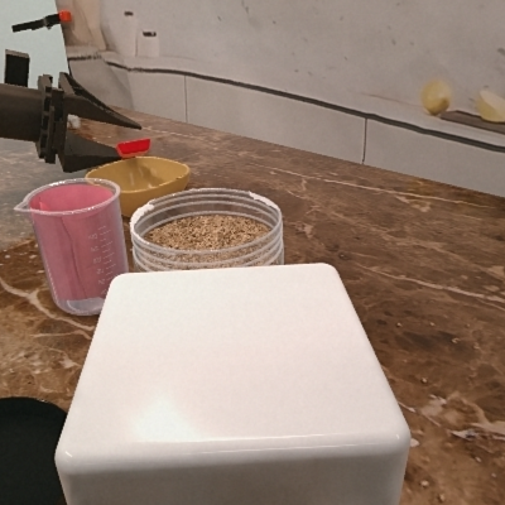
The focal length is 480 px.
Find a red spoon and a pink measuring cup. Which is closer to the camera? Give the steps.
Red spoon: at (144, 144), depth ≈ 43.9 cm
Pink measuring cup: at (77, 250), depth ≈ 30.6 cm
Depths: 30.6 < 43.9
Closer: pink measuring cup
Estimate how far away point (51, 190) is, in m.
0.333
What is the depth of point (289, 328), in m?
0.099
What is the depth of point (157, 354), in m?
0.094
